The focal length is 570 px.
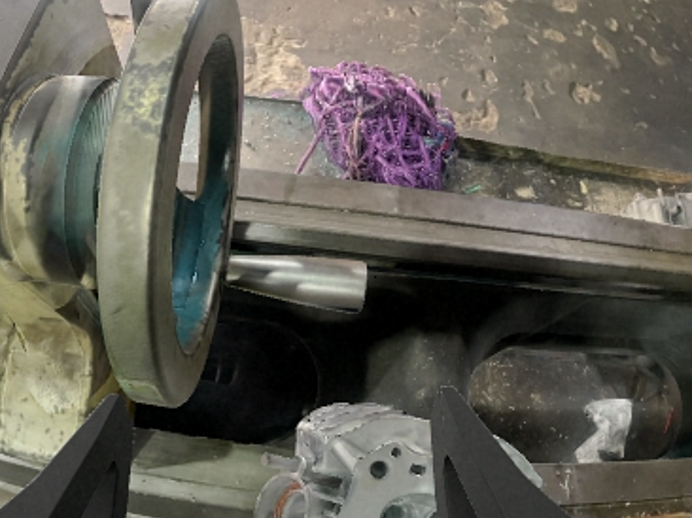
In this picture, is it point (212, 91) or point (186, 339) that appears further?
point (212, 91)

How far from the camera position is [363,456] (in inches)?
12.60

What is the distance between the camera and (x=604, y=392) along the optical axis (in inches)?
37.26

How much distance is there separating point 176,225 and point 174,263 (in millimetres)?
20

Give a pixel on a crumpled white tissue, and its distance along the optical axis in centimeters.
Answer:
(615, 424), 89.3 centimeters

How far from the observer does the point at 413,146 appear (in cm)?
87.7

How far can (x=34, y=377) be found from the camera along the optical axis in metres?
0.302

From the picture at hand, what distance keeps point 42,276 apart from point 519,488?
0.191 metres

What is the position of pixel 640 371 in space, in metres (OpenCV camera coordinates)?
(0.555, 0.214, 0.968)

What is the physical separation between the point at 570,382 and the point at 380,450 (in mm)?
738

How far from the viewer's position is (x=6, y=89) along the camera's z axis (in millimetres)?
179

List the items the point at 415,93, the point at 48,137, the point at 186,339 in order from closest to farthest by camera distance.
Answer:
the point at 48,137, the point at 186,339, the point at 415,93

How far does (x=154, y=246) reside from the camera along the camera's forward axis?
145mm

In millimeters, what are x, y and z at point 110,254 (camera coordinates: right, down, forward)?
(-62, -1, 143)

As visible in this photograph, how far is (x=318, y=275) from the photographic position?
27.6cm

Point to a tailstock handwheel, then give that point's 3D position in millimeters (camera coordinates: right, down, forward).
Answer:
[148, 345], at (-57, 25, 157)

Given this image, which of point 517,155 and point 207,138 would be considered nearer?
point 207,138

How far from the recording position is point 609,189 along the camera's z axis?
3.622 feet

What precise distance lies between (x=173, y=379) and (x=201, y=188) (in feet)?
0.424
